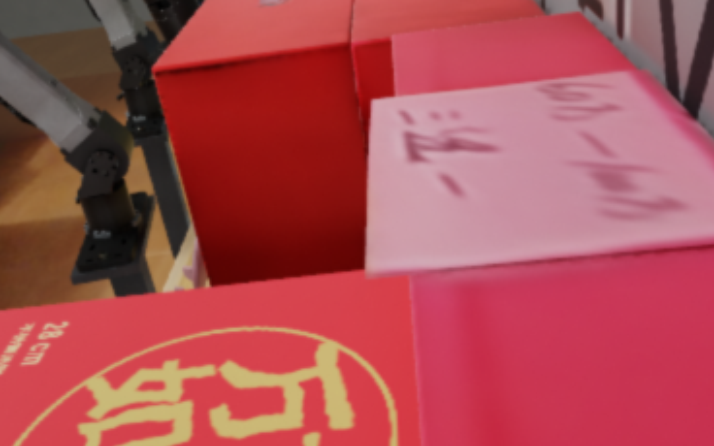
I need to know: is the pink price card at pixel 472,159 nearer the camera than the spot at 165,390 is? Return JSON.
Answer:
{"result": true}
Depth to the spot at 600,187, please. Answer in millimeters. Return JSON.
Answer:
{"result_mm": 201}
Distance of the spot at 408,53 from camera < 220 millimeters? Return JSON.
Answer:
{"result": false}
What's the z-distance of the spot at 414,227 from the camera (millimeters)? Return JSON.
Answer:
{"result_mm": 196}
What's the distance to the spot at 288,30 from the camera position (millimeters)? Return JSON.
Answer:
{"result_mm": 503}
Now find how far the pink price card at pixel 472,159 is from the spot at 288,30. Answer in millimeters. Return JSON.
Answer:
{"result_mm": 305}
